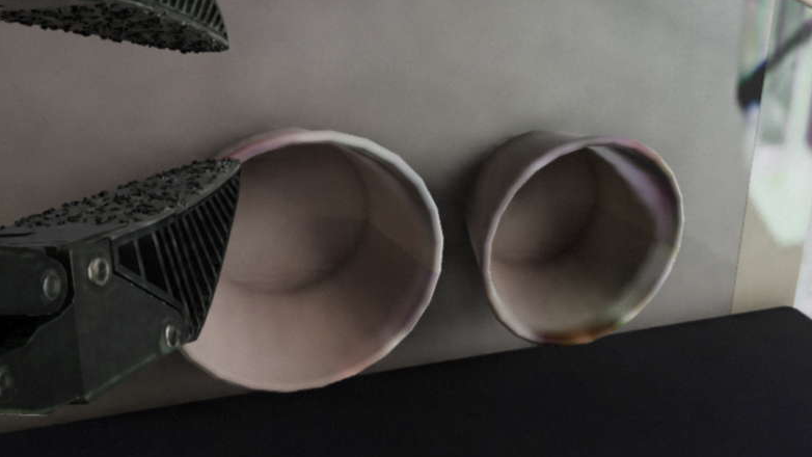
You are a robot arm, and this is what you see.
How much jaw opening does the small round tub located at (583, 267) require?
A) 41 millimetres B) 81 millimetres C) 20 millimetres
B
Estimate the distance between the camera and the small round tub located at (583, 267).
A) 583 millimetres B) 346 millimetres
B
